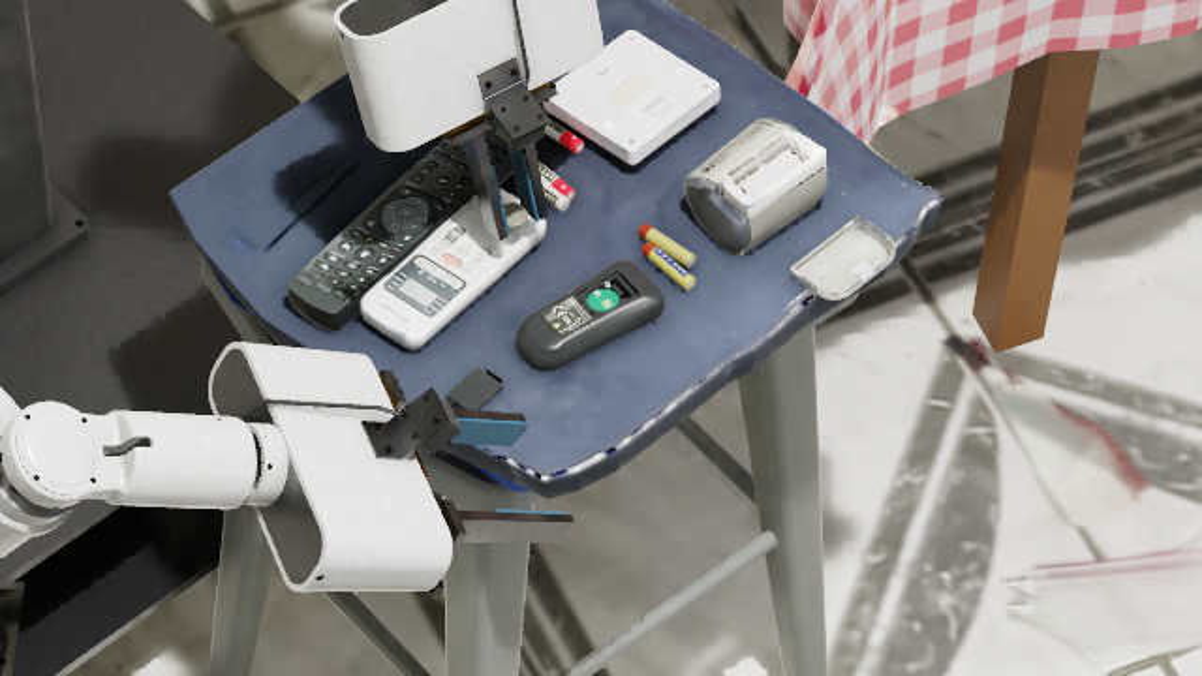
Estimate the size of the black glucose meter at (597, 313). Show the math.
Physical size: about 9.8 cm
Opposite edges: (524, 358), (653, 279)
Size in the image = sqrt((653 - 524)^2 + (358 - 279)^2) = 151 px
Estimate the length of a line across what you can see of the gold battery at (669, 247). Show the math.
Physical size: about 4.3 cm
Opposite edges: (640, 228), (694, 264)
Size in the image = sqrt((694 - 640)^2 + (264 - 228)^2) = 65 px
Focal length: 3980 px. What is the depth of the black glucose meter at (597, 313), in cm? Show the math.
Depth = focal length * physical size / size in the image = 3980 * 9.8 / 151 = 258.3 cm
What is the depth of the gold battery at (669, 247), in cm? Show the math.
Depth = focal length * physical size / size in the image = 3980 * 4.3 / 65 = 263.3 cm
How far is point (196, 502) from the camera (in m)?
2.189
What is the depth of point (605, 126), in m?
2.587
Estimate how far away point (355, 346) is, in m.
2.513
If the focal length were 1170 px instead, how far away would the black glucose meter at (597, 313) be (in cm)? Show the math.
Depth = focal length * physical size / size in the image = 1170 * 9.8 / 151 = 75.9 cm
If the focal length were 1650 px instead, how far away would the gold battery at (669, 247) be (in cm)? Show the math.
Depth = focal length * physical size / size in the image = 1650 * 4.3 / 65 = 109.2 cm
